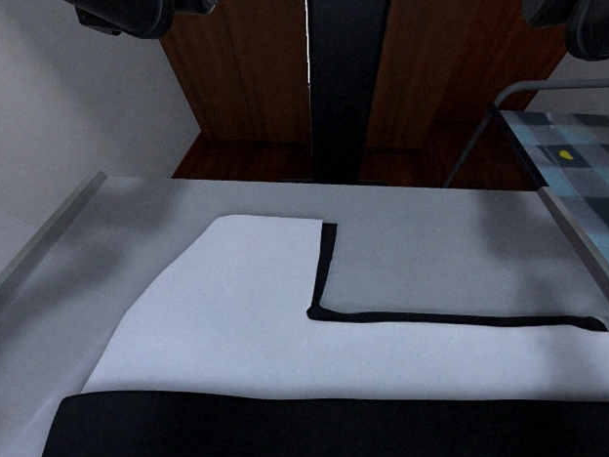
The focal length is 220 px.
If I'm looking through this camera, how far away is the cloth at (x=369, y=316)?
26.3 centimetres
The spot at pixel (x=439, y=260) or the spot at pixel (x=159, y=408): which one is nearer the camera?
The spot at pixel (x=159, y=408)
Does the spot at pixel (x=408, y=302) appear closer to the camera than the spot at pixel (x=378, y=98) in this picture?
Yes
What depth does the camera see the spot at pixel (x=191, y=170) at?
164.5 centimetres
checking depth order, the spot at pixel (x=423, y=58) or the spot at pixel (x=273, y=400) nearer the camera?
The spot at pixel (x=273, y=400)
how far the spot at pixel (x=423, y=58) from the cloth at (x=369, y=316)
144.5 centimetres
